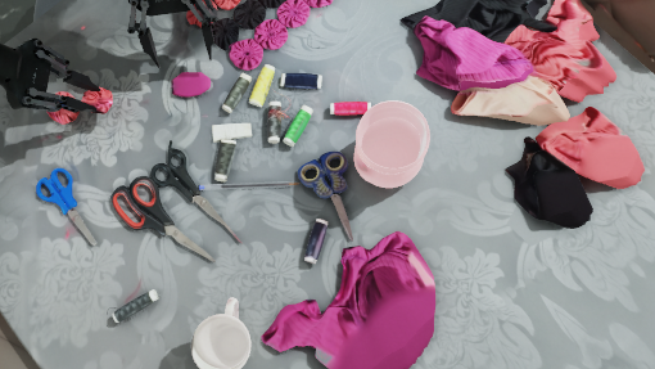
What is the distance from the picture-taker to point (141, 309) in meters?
0.794

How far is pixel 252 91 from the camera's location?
860 millimetres

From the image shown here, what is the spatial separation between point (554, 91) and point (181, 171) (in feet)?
1.708

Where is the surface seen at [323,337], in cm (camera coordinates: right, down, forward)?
(-0.6, 19.5, 76.7)

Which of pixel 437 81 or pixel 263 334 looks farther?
pixel 437 81

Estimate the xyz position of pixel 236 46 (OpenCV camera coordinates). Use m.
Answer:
(-0.134, -0.204, 0.880)

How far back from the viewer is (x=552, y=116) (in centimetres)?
82.0

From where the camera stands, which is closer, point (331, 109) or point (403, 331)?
point (403, 331)

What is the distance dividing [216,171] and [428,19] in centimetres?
37.3

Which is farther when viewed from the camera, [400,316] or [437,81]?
[437,81]

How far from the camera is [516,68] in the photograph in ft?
2.658

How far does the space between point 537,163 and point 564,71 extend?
130mm

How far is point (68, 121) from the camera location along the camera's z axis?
2.855 feet

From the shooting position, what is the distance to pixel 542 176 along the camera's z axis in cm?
78.4

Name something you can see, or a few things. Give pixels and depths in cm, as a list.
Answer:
- crumpled magenta fabric (398, 309): 75.8 cm
- magenta rosette (190, 85): 86.8 cm
- olive grey thread spool (236, 88): 85.5 cm
- black handled scissors (171, 179): 83.9 cm
- black fabric (486, 1): 86.3 cm

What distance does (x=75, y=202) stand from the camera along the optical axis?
839mm

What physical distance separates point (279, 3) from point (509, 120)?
0.377 m

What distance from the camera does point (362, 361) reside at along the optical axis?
0.752 meters
